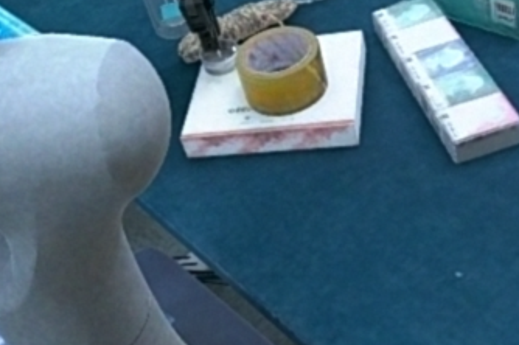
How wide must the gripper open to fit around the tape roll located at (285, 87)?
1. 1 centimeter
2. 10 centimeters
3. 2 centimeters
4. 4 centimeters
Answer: 2
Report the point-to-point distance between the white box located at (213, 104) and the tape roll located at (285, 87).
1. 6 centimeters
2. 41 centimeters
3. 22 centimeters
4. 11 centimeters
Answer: 4
